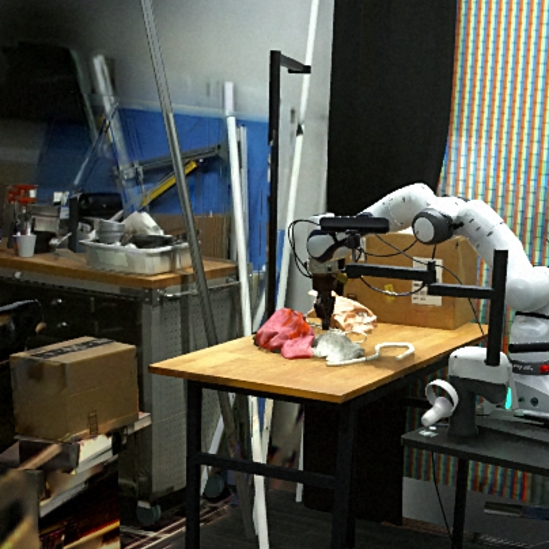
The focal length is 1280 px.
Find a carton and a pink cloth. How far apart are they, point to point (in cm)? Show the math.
Carton: at (59, 394), depth ≈ 382.8 cm
Pink cloth: at (291, 337), depth ≈ 374.9 cm
Gap across the image ≈ 72.5 cm
Depth gap = 382.8 - 374.9 = 7.9 cm
Total distance = √(gap across the image² + depth gap²) = √(72.5² + 7.9²) = 72.9 cm
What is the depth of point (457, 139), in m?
4.59
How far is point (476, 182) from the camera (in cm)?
458.3
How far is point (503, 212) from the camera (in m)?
4.56
